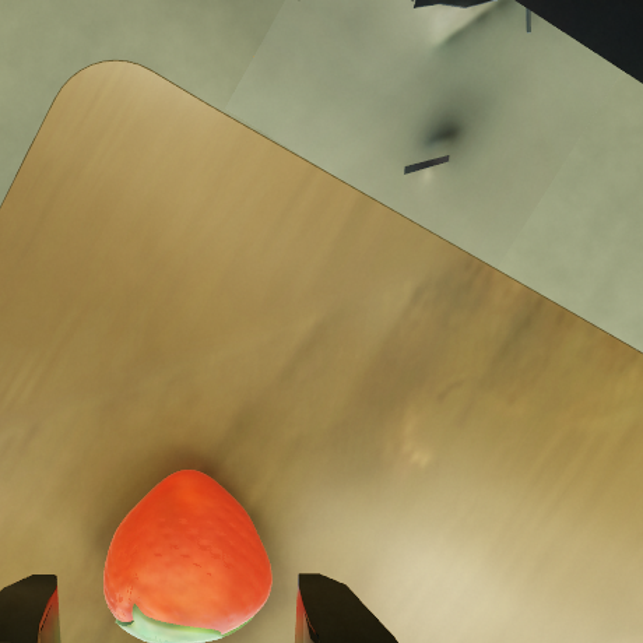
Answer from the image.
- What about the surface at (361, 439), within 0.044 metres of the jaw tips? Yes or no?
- no
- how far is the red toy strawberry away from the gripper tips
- about 0.024 metres
